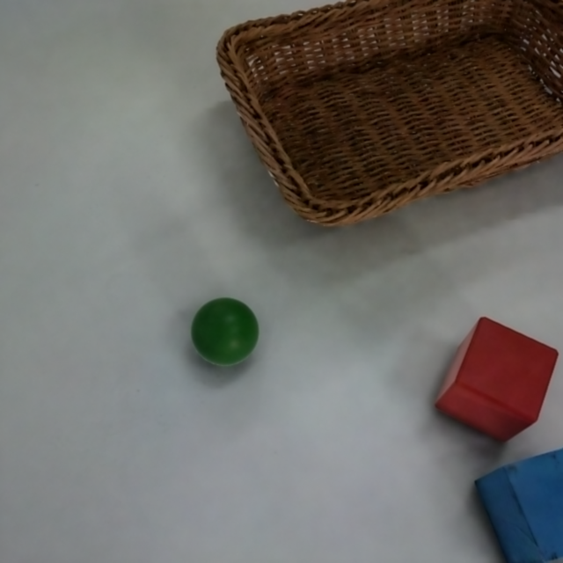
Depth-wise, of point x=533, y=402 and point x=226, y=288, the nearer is point x=533, y=402.
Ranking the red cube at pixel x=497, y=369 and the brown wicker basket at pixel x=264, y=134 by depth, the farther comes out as the brown wicker basket.
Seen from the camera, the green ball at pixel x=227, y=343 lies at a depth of 36.1 cm.
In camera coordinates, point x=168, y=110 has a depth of 50.1 cm.
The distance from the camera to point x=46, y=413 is 37.7 cm.
